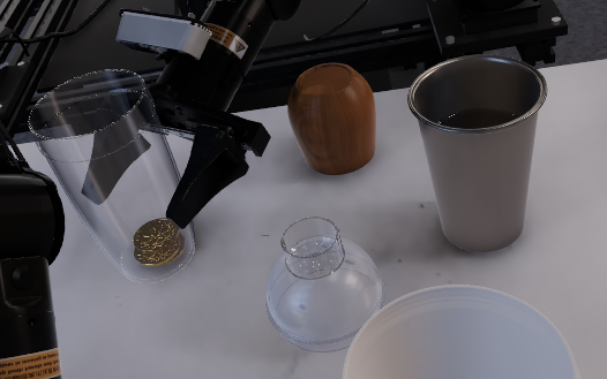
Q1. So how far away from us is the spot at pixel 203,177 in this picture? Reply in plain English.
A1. Roughly 565 millimeters.

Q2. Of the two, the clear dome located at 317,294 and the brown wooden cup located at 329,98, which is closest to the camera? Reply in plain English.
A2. That would be the clear dome.

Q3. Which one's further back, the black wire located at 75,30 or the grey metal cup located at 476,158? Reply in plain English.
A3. The black wire, by depth.

